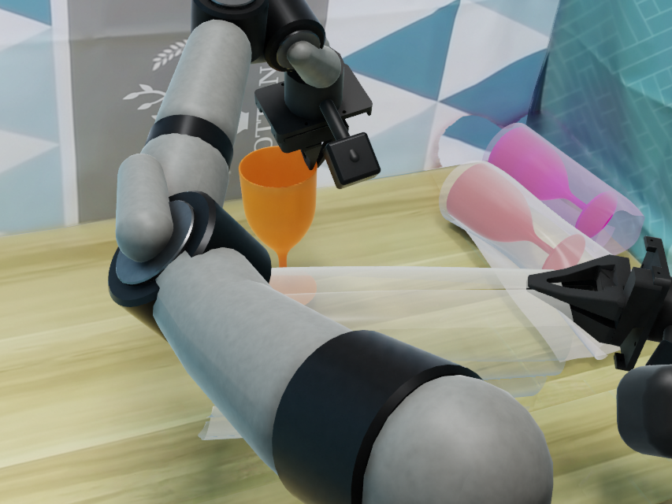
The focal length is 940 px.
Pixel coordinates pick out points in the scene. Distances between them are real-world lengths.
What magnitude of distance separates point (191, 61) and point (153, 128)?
0.231ft

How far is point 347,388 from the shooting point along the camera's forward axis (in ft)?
1.31

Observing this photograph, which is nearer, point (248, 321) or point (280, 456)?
point (280, 456)

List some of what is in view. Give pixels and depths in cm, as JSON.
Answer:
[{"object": "orange wine glass", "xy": [284, 209], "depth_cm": 96.9}]

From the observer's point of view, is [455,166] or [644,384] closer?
[644,384]

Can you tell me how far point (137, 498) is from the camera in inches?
33.79

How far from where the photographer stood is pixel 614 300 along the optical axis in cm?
75.8

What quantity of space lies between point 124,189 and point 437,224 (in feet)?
2.31

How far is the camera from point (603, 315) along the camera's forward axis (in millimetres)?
769

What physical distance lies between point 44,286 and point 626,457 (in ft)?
2.17

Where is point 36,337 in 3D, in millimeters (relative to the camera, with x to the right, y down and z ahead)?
(-321, 92, 1010)

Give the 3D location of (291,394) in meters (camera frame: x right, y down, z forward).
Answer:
(-0.020, 0.063, 0.417)

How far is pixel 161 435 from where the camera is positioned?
0.92 m

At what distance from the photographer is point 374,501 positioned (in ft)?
1.22

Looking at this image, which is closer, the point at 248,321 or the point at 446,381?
the point at 446,381

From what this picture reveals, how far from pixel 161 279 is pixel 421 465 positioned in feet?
0.80

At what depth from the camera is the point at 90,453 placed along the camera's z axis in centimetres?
89.4

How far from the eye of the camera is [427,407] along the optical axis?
373 mm
